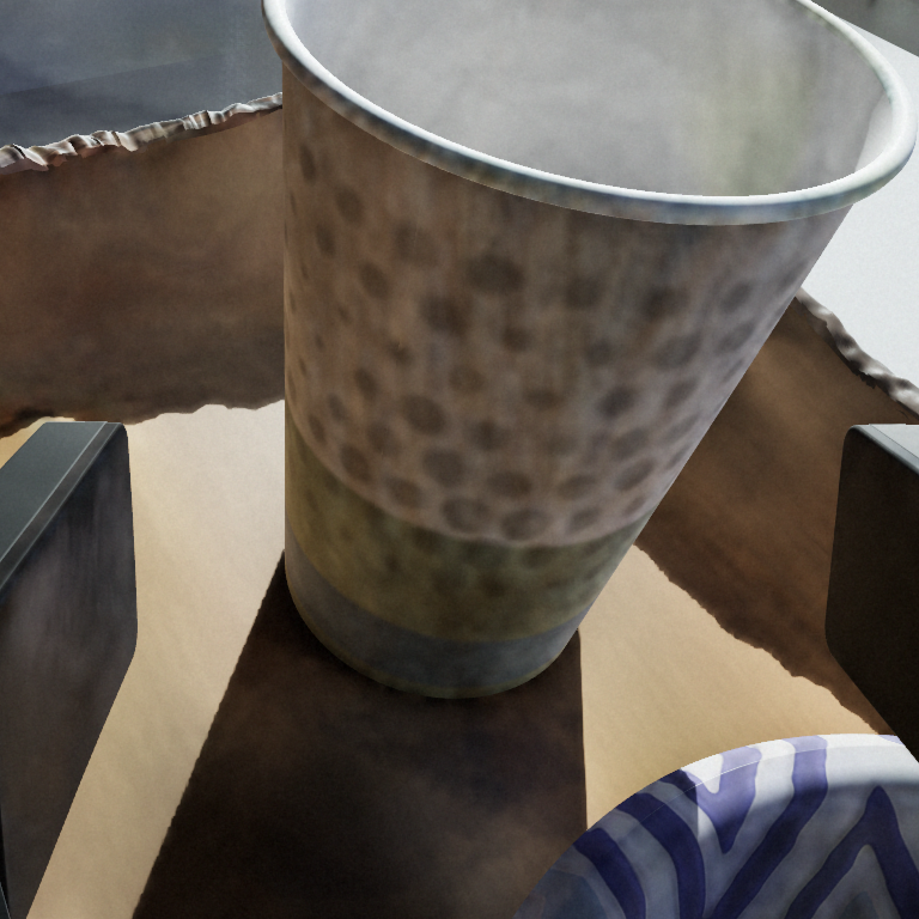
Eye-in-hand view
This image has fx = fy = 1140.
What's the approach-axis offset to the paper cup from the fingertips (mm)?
29 millimetres
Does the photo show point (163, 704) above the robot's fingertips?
No
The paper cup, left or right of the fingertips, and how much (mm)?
Right by 18 millimetres
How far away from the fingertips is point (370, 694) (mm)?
108 millimetres
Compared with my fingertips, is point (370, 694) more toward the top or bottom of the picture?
Bottom
